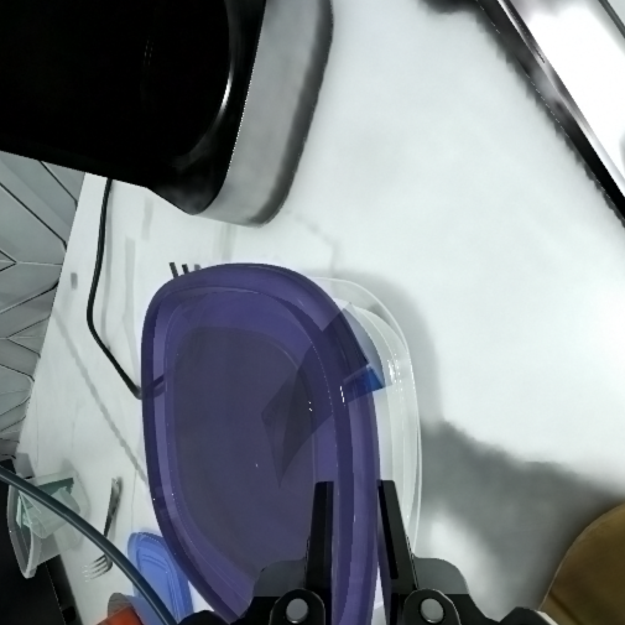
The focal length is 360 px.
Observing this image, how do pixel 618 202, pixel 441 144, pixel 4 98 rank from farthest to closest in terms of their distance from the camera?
pixel 4 98 → pixel 441 144 → pixel 618 202

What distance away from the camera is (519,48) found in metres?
0.147

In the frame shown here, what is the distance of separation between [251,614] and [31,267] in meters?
0.567

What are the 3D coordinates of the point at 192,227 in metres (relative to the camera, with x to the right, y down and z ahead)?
(-0.094, -0.065, 0.317)

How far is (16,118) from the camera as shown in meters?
0.231

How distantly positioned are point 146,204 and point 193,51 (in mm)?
171

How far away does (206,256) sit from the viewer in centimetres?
30.5

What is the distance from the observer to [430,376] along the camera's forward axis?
0.176 meters

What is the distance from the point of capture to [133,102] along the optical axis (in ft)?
0.903

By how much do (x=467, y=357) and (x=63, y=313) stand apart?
561 millimetres

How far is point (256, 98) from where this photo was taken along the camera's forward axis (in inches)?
7.88

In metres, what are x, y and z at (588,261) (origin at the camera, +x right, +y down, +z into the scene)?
(0.107, -0.018, 0.134)

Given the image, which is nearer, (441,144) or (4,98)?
(441,144)

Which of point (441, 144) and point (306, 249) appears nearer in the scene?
point (441, 144)

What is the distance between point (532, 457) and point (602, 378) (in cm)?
4.4

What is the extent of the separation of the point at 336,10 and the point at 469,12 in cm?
8.0

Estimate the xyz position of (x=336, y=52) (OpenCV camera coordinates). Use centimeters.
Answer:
(1.5, -13.7, 21.7)

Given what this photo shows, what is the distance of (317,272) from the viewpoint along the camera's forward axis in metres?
0.226

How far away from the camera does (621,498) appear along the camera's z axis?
0.122 meters

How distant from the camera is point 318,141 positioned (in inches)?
8.87

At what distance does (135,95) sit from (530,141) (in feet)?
0.822

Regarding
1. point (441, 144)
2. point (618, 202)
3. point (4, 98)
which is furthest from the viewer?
point (4, 98)
